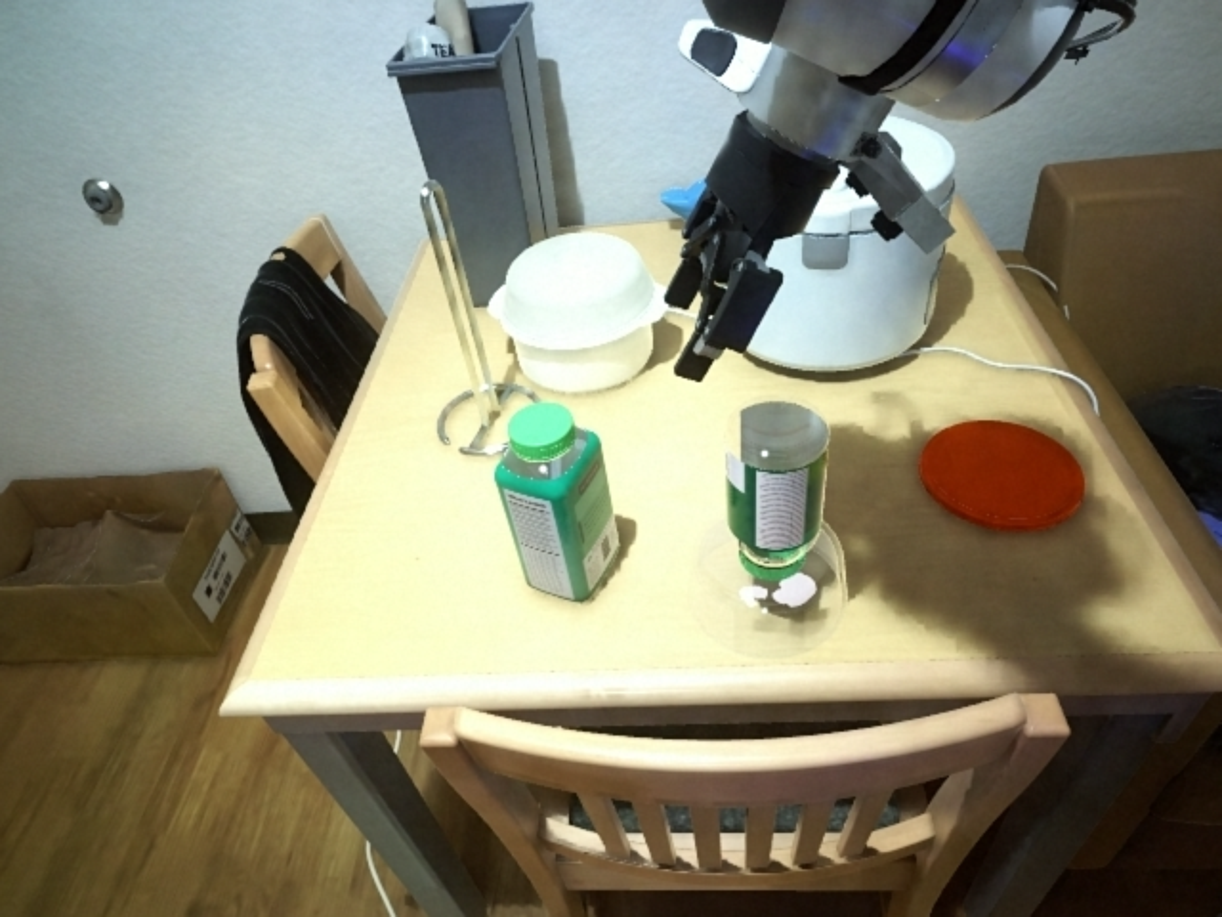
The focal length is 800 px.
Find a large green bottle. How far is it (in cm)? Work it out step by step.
Pixel: (550, 537)
Edge pixels: (511, 533), (612, 503)
Size in pixels = √((612 − 511)² + (533 − 503)²) = 105 px
Actual size ≈ 10.2 cm
Depth = focal length × actual size / size in pixels = 800 × 10.2 / 105 = 77.7 cm
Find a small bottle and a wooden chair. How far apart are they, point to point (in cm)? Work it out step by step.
Small bottle: pixel (760, 434), depth ≈ 60.8 cm
Wooden chair: pixel (650, 782), depth ≈ 57.0 cm
Offset across the image ≈ 26.3 cm
Depth offset = 60.8 − 57.0 = 3.8 cm
Total distance = √(offset across the image² + depth offset²) = √(26.3² + 3.8²) = 26.6 cm
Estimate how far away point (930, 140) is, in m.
0.91
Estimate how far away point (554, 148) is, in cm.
130.0
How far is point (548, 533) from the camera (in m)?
0.72
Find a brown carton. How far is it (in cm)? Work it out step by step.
Pixel: (92, 535)
Edge pixels: (127, 475), (133, 658)
Size in pixels = √((133 − 127)² + (658 − 475)²) = 183 px
Actual size ≈ 41.6 cm
Depth = focal length × actual size / size in pixels = 800 × 41.6 / 183 = 181.9 cm
